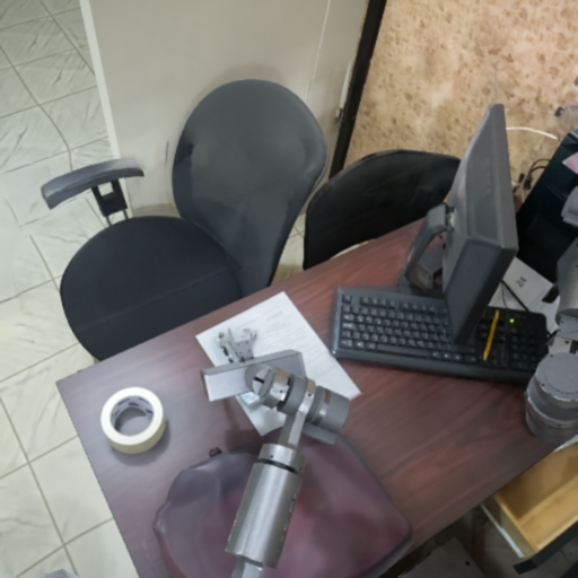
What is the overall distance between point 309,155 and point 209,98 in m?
0.345

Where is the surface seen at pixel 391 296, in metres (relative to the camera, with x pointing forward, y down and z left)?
(1.282, 0.016, -0.221)

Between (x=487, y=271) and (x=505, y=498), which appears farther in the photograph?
(x=505, y=498)

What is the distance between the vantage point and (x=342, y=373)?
1.207 m

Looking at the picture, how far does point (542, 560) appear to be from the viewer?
1.071 m

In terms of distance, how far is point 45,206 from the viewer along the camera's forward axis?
2318 mm

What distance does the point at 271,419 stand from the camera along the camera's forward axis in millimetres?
1139

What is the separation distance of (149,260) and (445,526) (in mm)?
1035

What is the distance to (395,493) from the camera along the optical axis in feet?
3.557

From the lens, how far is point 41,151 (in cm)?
247.4

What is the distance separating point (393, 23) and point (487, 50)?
340 mm

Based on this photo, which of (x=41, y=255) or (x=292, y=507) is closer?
(x=292, y=507)

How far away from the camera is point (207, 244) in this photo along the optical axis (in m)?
1.722

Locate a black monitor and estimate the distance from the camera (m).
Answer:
(484, 231), 1.002 m

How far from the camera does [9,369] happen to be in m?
1.933

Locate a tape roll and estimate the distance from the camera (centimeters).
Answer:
(147,397), 109.3 centimeters

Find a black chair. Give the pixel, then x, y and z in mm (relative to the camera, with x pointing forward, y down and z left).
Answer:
[130,295], at (1592, 17, 427)

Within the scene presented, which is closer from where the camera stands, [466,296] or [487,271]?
[487,271]

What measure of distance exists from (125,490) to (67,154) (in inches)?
71.71

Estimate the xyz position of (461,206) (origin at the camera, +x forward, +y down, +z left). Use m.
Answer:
(1.131, -0.159, -0.329)
